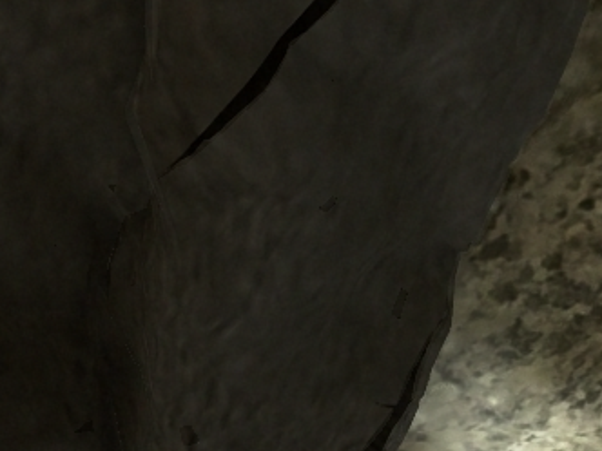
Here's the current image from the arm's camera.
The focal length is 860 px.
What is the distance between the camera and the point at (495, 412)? about 27.2 cm
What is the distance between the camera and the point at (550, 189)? about 23.4 cm
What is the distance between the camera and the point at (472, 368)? about 26.4 cm
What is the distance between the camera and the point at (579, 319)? about 25.4 cm
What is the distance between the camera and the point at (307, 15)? about 14.0 cm
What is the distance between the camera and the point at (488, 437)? about 27.7 cm
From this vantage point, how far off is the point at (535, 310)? about 25.3 cm
